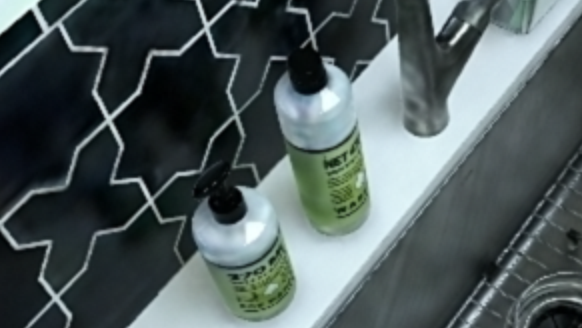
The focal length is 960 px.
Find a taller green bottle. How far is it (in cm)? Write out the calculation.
Position in the image: (331, 151)
Edges: (290, 160), (361, 142)
Apparent span = sqrt((361 - 290)**2 + (160 - 142)**2) = 73 px
Actual span ~ 6.0 cm
Depth = focal length * actual span / apparent span = 960 * 6.0 / 73 = 78.9 cm
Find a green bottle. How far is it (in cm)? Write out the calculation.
Position in the image: (243, 279)
Edges: (208, 268), (285, 242)
Apparent span = sqrt((285 - 208)**2 + (268 - 242)**2) = 81 px
Actual span ~ 6.5 cm
Depth = focal length * actual span / apparent span = 960 * 6.5 / 81 = 77.0 cm
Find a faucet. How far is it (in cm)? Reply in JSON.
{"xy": [437, 65], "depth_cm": 86.8}
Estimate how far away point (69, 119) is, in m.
0.662
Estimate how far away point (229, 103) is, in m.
0.811
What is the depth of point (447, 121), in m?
0.932
